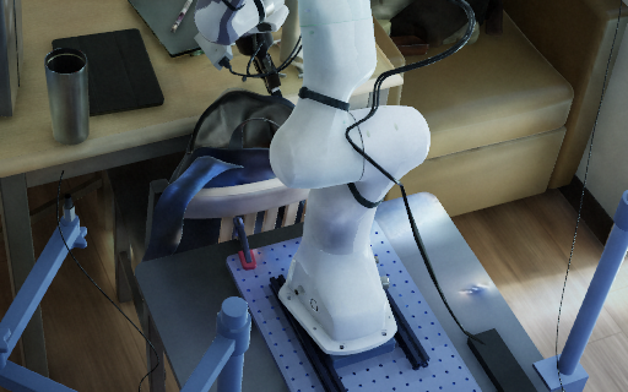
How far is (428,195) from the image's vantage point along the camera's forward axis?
2.297m

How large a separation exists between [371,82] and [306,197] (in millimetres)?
418

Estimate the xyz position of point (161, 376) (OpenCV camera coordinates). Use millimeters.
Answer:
(-342, 406, 2606)

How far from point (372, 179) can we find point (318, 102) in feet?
0.506

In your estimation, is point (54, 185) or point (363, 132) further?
point (54, 185)

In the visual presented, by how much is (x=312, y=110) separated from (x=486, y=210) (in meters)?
1.718

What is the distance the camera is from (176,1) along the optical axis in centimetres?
263.7

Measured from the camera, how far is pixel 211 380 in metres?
1.421

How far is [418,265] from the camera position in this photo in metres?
2.166

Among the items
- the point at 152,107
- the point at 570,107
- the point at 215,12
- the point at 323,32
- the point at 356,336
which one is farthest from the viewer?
the point at 570,107

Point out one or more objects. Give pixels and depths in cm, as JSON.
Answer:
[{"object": "steel tumbler", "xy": [72, 129], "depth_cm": 227.8}]

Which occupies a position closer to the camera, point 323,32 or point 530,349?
point 323,32

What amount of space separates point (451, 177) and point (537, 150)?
10.48 inches

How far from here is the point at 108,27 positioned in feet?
8.474

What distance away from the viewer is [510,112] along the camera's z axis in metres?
3.030

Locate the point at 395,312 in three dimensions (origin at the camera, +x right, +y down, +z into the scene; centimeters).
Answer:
(14.3, 20.6, 204.0)

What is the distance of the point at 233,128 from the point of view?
2363mm

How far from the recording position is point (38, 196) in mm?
3249
